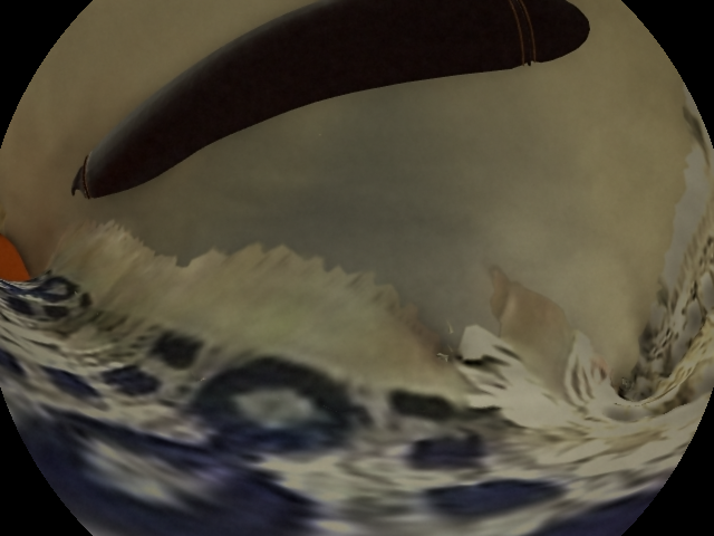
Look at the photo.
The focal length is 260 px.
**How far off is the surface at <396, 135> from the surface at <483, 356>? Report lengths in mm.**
86 millimeters

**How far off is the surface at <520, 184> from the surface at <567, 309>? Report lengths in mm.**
55 millimeters

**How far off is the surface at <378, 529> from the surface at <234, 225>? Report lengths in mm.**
108 millimeters

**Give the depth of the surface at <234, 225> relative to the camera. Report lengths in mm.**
99 millimeters

